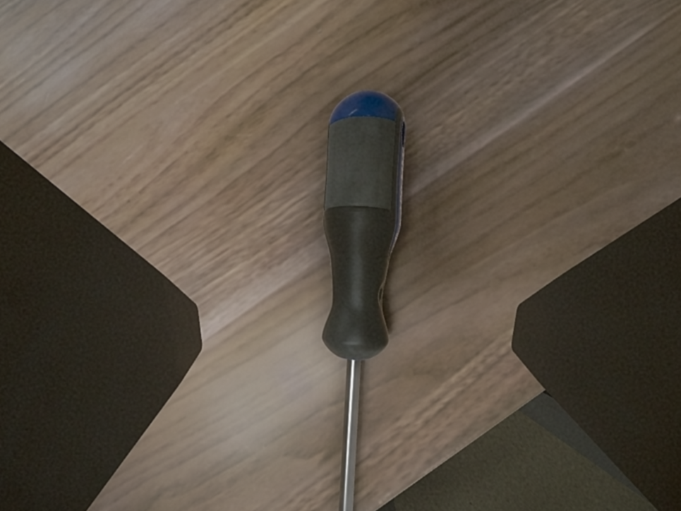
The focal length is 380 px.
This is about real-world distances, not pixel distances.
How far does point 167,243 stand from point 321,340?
0.089 metres

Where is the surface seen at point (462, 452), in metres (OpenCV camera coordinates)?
(0.328, 0.531, 1.020)

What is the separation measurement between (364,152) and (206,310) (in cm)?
10.4

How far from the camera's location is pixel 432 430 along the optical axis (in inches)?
6.82

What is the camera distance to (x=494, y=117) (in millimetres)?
187

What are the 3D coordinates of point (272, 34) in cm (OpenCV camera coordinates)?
(-3.5, -11.2, 19.4)

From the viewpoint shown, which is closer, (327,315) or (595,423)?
(595,423)

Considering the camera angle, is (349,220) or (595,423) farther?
(349,220)

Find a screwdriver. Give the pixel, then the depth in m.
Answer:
(356, 284), 0.154 m

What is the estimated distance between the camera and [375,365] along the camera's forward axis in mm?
177

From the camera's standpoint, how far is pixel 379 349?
0.507ft

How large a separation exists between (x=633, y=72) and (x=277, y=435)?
0.797ft

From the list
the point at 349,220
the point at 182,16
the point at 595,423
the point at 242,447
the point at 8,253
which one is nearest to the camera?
the point at 8,253

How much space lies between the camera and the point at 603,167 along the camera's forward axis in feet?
0.600

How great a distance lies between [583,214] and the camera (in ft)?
0.593

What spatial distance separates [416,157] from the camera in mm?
186

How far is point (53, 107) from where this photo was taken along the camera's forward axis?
193 mm

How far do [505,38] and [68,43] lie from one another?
223mm
